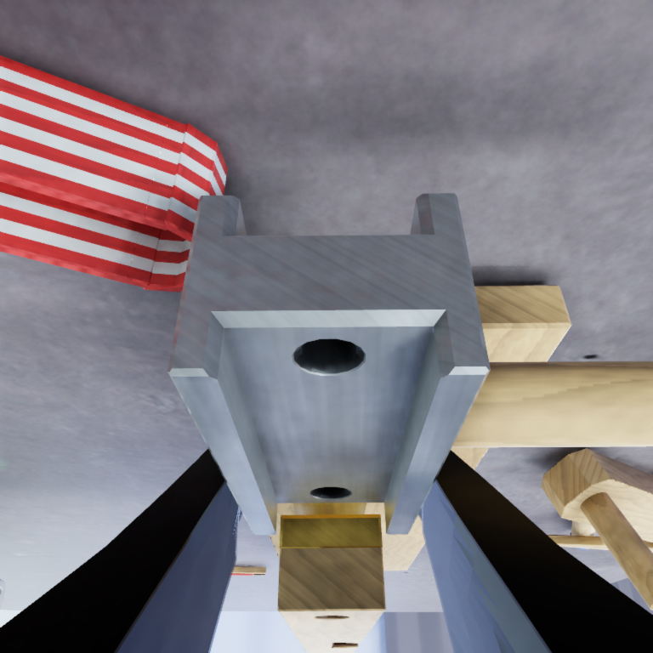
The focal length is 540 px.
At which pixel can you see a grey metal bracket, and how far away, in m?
(298, 323), 0.058 m

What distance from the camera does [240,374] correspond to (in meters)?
0.067

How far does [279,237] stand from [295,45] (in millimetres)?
49

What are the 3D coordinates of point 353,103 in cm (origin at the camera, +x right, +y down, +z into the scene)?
(0.5, -4.3, 10.4)

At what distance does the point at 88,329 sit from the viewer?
16.8 centimetres

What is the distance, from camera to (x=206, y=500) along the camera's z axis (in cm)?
8.0

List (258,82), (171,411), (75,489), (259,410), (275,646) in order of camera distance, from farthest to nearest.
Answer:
(275,646) > (75,489) > (171,411) > (258,82) > (259,410)

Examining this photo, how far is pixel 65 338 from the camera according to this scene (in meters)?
0.173

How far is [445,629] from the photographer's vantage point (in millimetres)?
1403

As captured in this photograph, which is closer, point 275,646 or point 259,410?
point 259,410

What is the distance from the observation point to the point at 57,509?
339 mm

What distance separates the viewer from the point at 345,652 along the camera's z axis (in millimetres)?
247

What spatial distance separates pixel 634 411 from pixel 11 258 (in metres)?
0.145

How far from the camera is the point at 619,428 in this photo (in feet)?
0.273

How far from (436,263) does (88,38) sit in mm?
75

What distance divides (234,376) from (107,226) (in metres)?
0.060

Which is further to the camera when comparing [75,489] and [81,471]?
[75,489]

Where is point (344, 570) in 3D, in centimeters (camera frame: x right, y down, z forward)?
(0.4, 5.1, 11.2)
